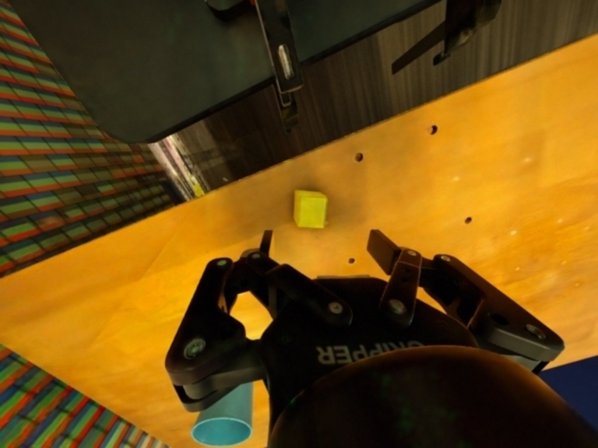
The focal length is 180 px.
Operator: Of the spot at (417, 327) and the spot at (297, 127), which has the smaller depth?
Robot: The spot at (417, 327)
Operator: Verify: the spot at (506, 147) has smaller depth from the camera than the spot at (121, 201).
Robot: Yes
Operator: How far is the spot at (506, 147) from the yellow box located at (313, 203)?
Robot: 229 mm
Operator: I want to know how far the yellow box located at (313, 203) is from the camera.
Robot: 179 mm
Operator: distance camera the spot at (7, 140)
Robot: 372 mm
